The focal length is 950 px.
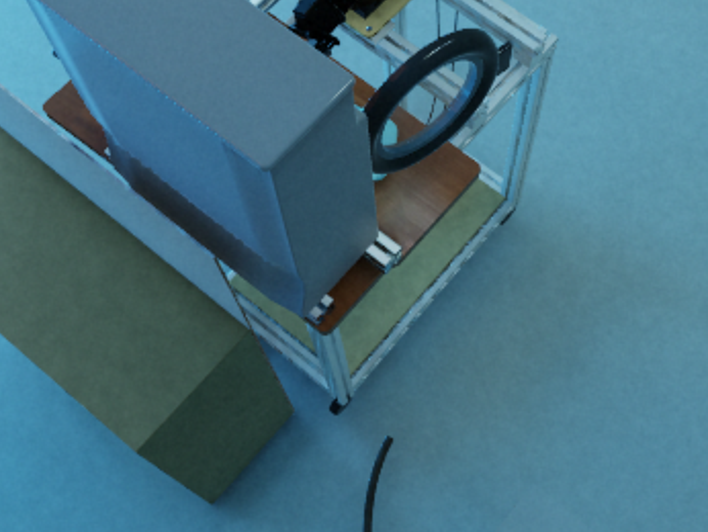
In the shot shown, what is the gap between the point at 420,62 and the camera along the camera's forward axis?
3.847ft

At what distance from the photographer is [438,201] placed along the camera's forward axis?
1.477 m

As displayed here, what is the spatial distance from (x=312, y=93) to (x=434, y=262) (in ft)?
3.703

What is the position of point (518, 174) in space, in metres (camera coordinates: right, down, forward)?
(0.352, -0.195, 2.015)

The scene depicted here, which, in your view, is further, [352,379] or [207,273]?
[352,379]

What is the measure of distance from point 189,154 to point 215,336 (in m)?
0.514

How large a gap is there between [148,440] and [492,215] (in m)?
0.968

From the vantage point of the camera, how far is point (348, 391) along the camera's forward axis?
2.003m

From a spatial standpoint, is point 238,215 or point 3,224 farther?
point 3,224

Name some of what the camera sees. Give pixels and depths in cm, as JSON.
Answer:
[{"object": "grey washing machine door", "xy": [440, 70], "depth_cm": 124.4}, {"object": "large rectangular box", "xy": [76, 314], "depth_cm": 160.6}]

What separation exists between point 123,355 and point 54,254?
8.60 inches

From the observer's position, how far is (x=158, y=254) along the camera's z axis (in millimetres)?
1633

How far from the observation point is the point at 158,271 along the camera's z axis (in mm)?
1625

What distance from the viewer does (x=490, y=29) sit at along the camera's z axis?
5.168 feet

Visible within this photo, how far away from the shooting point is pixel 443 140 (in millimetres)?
1383

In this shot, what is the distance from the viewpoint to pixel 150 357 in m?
1.570

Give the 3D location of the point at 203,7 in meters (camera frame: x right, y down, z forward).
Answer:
(-0.159, -0.277, 1.043)
